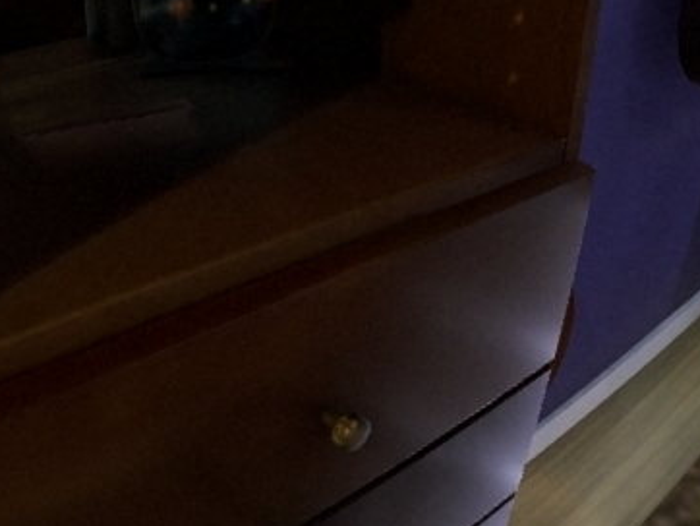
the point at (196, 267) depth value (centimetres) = 22
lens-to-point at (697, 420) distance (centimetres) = 177
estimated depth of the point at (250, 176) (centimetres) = 29
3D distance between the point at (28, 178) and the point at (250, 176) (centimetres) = 10
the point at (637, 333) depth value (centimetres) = 186
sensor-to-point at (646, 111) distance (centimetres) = 134
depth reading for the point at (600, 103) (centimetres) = 120
